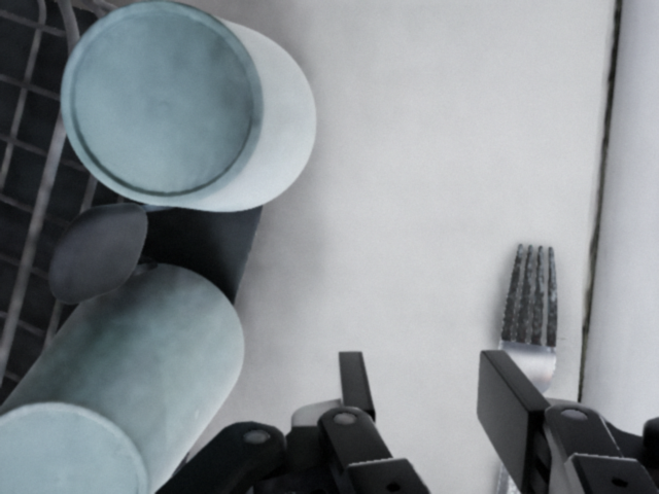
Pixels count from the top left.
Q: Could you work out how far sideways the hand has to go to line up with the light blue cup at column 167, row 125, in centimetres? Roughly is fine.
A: 7 cm left.
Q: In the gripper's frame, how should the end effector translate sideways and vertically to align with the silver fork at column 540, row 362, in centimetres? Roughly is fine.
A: 8 cm right, then 4 cm down.
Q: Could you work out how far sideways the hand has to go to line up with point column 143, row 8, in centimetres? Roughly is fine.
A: 7 cm left.
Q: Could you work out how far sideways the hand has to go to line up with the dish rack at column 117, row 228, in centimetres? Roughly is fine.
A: 10 cm left.
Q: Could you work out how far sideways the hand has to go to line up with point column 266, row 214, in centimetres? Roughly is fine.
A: 6 cm left.
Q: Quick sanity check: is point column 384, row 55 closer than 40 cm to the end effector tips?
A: Yes.
